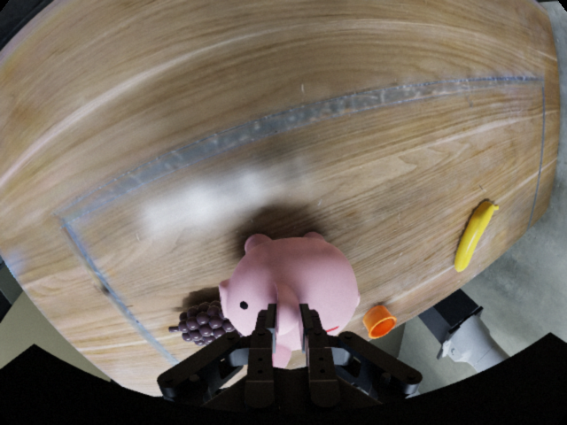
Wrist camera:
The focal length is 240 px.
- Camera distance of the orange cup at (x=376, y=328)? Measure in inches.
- 15.7 in
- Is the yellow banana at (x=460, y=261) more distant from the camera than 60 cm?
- No
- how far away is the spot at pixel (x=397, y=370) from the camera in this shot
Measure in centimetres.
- 9.1 cm
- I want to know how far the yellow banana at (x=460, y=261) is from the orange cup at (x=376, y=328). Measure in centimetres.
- 21.5 cm
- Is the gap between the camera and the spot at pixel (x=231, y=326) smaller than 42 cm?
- Yes
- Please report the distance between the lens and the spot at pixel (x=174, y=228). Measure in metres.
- 0.258 m
